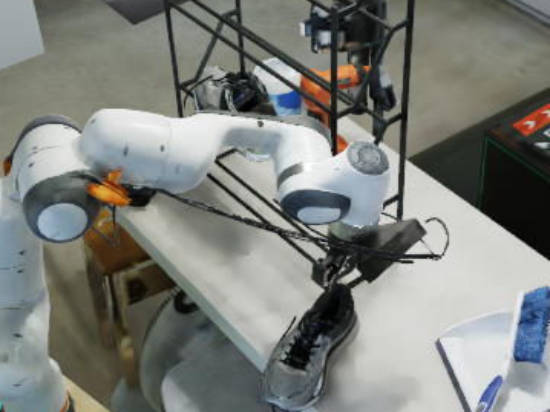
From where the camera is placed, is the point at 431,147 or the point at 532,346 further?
the point at 431,147

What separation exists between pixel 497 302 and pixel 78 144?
947mm

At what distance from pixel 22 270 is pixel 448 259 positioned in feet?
3.067

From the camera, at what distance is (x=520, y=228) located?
122.91 inches

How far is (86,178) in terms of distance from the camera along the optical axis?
1.449 m

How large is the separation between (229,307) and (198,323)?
430 mm

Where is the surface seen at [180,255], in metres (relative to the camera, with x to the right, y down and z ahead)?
(-0.199, 0.103, 2.176)

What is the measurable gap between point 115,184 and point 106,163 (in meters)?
0.034

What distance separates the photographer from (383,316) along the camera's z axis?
202.0 cm

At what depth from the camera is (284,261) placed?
214.9 centimetres

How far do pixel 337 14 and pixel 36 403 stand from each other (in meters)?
0.817

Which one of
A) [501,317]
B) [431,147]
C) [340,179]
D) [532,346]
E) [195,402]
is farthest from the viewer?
[431,147]

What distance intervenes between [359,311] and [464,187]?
5.484 ft

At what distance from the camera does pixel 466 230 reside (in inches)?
86.58

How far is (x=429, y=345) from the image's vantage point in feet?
6.426

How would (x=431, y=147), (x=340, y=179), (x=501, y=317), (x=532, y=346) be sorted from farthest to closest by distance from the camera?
1. (x=431, y=147)
2. (x=501, y=317)
3. (x=532, y=346)
4. (x=340, y=179)

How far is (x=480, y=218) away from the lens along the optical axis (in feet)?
7.306

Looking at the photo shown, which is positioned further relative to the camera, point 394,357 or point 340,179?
point 394,357

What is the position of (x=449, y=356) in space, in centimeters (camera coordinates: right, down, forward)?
(32.7, 28.1, 192.0)

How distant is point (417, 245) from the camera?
2.169 metres

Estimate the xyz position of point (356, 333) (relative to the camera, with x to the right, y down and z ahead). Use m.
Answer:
(0.156, 0.245, 1.978)

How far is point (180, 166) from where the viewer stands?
1.499 metres
